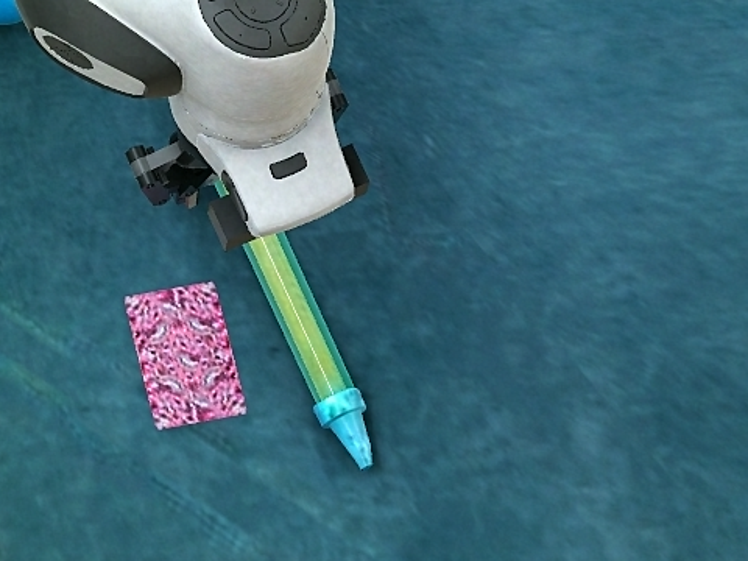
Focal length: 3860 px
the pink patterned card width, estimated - 0.06 m
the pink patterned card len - 0.09 m
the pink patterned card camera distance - 2.39 m
